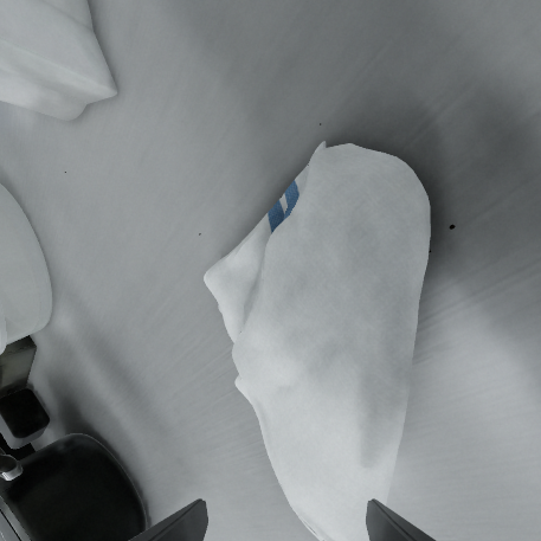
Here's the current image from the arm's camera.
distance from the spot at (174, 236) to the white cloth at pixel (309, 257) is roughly 15.7 cm
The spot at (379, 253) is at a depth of 9.0 cm.
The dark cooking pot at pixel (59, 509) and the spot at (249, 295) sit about 42.4 cm from each other.
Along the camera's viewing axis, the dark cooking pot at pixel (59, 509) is 30.1 cm out.
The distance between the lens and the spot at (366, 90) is 13.1 cm.
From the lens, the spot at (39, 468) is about 34.0 cm away.
